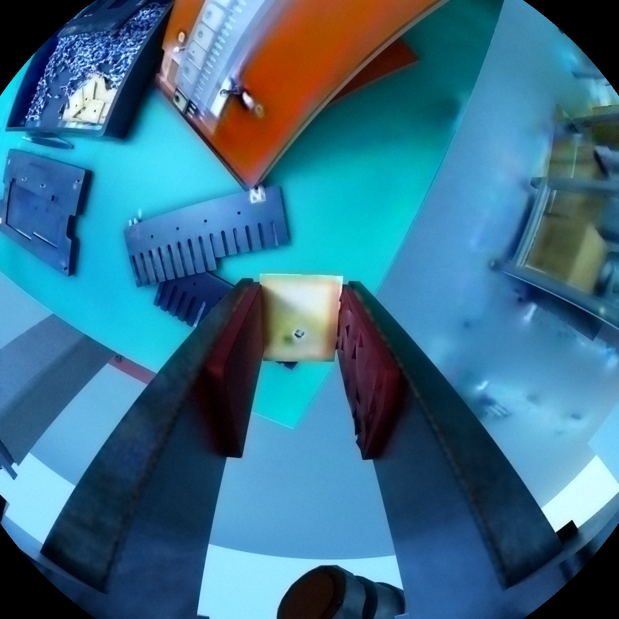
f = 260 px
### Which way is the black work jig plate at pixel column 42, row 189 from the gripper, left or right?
left

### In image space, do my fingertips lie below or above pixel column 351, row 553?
above

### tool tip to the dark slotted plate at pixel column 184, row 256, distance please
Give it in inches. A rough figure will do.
7 in

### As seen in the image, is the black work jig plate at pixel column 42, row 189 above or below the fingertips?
above

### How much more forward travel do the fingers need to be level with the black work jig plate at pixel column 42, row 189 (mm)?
139 mm

